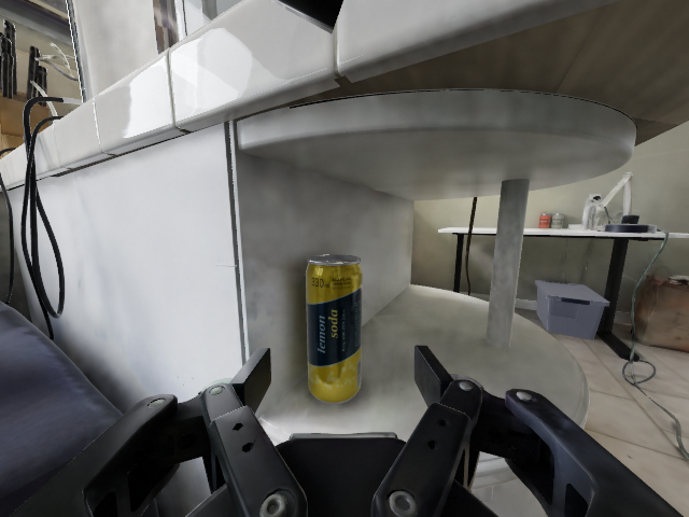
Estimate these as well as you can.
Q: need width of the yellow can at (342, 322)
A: 2.1 inches.
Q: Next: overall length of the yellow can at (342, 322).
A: 5.9 inches.
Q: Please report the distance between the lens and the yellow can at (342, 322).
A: 8.7 inches.
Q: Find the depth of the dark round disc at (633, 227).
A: 49.9 inches.
